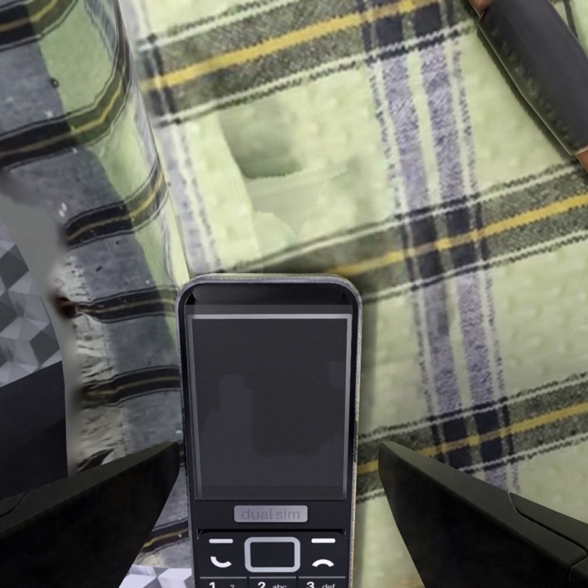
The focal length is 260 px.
The distance separating the surface at (172, 483) and the surface at (525, 69) is roughly fifteen centimetres.
Along the camera's viewing axis, the surface at (172, 483) is eight centimetres out.
The straight-line distance between the surface at (553, 23) and the surface at (261, 502) is fifteen centimetres.
Of the surface at (47, 464) and the surface at (351, 521), nearest the camera position is the surface at (351, 521).
